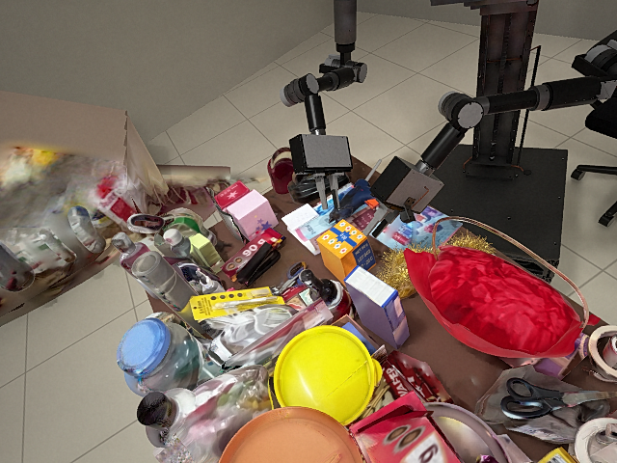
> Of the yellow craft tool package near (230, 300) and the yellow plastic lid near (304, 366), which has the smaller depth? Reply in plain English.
Between the yellow craft tool package near (230, 300) and the yellow plastic lid near (304, 366), the lens is nearest to the yellow plastic lid.
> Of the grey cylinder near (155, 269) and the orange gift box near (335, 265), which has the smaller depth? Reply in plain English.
Between the grey cylinder near (155, 269) and the orange gift box near (335, 265), the lens is nearest to the grey cylinder.
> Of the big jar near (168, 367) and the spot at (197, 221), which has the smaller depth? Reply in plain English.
Between the big jar near (168, 367) and the spot at (197, 221), the lens is nearest to the big jar near (168, 367).
